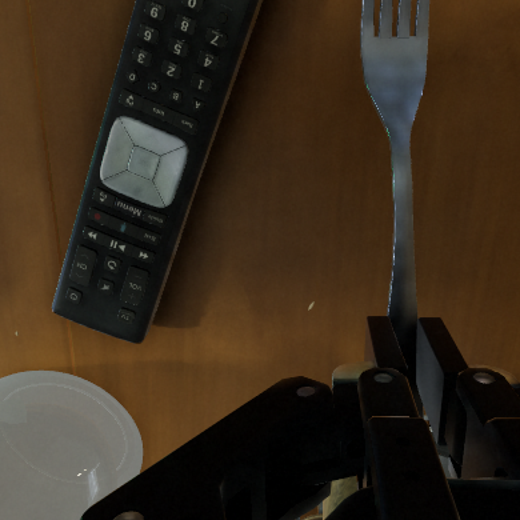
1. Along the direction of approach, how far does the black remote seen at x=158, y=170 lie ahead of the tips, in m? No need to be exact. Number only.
0.09
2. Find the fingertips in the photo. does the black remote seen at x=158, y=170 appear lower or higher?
higher
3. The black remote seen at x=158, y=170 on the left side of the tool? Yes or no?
yes
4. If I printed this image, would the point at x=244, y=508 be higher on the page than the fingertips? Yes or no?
no
